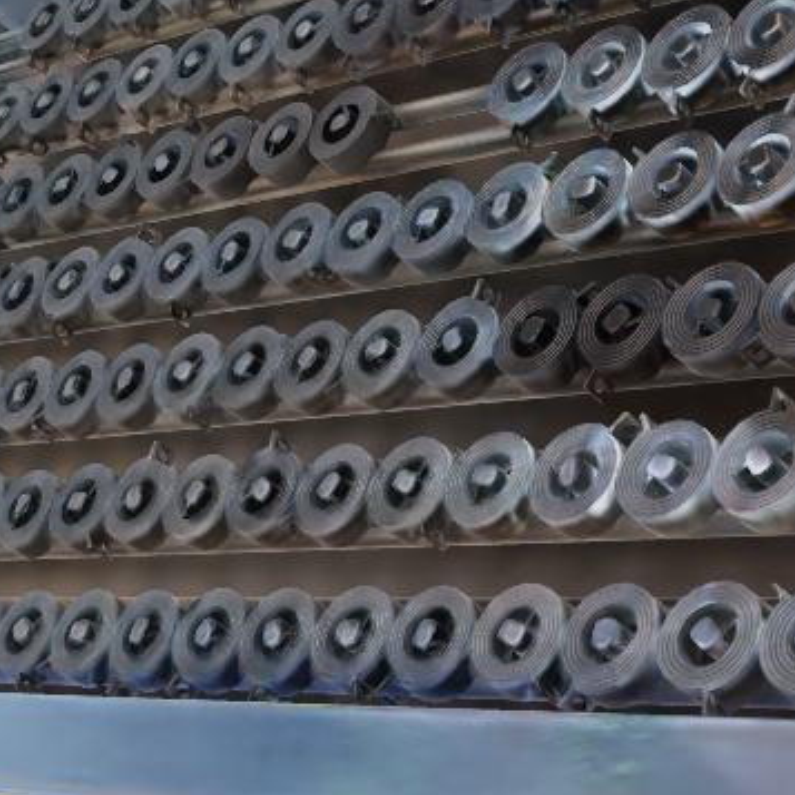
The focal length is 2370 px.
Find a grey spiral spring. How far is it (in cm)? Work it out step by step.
Pixel: (348, 143)
Opposite edges: (321, 162), (382, 100)
Size in pixels = √((382 − 321)² + (162 − 100)²) = 87 px
True size ≈ 2.1 cm
Depth = focal length × true size ÷ size in pixels = 2370 × 2.1 ÷ 87 = 57.2 cm
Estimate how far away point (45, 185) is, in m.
0.66
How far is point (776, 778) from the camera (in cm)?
37.0
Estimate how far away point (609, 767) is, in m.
0.40
